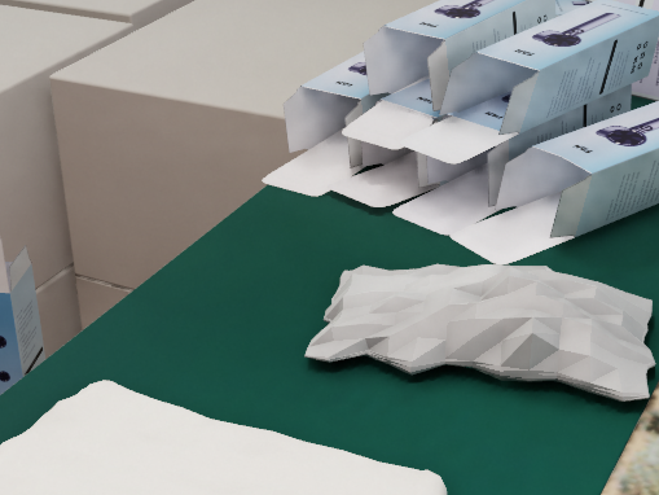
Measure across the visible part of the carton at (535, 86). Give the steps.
Actual span ≈ 6.9 cm
Edges: (512, 36), (550, 118)
Span in pixels = √((550 - 512)² + (118 - 36)²) = 90 px
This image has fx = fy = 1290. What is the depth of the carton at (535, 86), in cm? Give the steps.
Depth = focal length · actual span / span in pixels = 1290 · 6.9 / 90 = 98.9 cm
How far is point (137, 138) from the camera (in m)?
1.639
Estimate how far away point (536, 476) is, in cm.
67.2
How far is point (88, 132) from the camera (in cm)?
167.9
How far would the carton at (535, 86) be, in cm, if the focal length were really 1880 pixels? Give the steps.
Depth = focal length · actual span / span in pixels = 1880 · 6.9 / 90 = 144.1 cm
